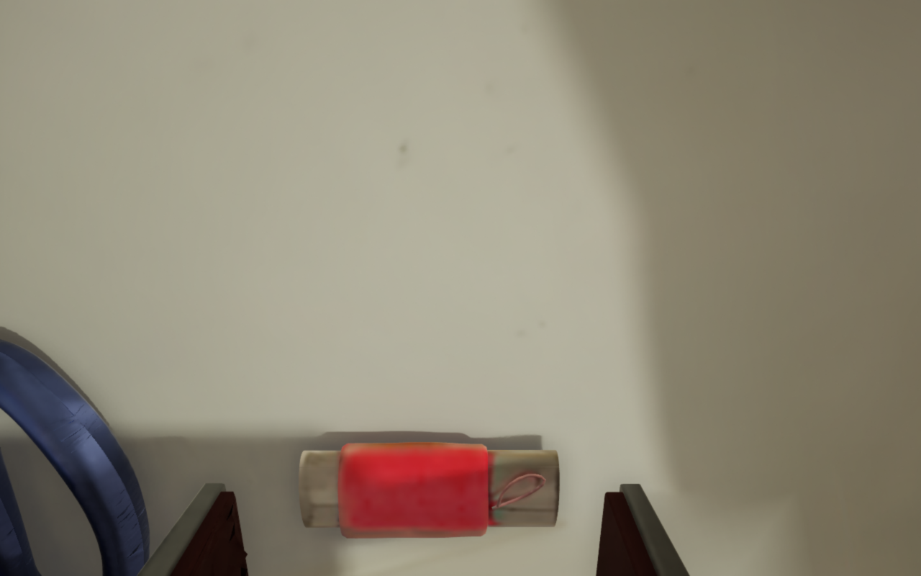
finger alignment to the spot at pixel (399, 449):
5 mm to the left, 11 mm up
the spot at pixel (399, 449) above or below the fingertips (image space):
above
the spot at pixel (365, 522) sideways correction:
12 mm to the left
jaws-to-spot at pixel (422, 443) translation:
1 mm to the left, 11 mm up, 13 mm forward
